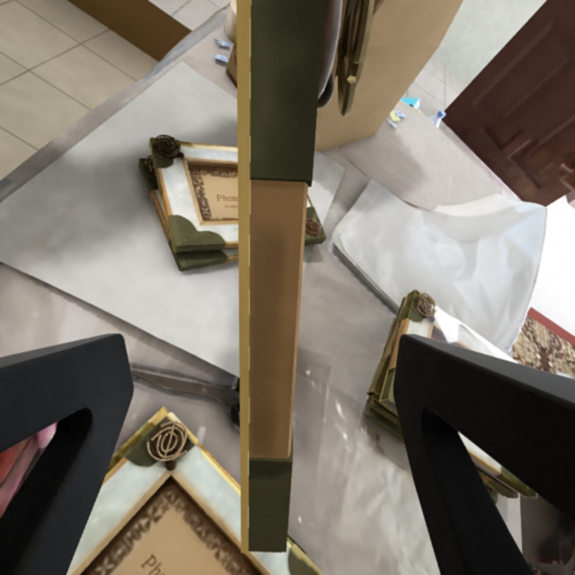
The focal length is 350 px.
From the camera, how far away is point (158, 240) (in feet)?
1.548

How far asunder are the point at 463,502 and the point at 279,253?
0.182 ft

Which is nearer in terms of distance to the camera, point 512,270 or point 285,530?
point 285,530

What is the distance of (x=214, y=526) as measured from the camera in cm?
33.9

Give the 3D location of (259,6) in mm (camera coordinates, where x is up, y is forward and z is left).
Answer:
(49, 62, 5)

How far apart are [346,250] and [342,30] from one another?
1.672 feet

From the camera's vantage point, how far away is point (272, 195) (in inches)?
2.97

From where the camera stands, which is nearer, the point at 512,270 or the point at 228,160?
the point at 228,160

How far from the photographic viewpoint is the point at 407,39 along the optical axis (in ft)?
1.878

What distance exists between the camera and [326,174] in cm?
68.1

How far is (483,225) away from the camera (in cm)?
67.3

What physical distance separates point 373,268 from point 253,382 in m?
0.532

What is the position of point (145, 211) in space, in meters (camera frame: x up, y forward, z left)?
(0.104, 0.485, 0.195)

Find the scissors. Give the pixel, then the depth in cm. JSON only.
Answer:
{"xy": [171, 375], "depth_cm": 39.9}

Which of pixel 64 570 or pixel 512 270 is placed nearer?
pixel 64 570

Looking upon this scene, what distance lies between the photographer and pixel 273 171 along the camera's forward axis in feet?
0.240

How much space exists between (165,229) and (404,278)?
1.286ft

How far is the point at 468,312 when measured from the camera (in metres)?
0.620
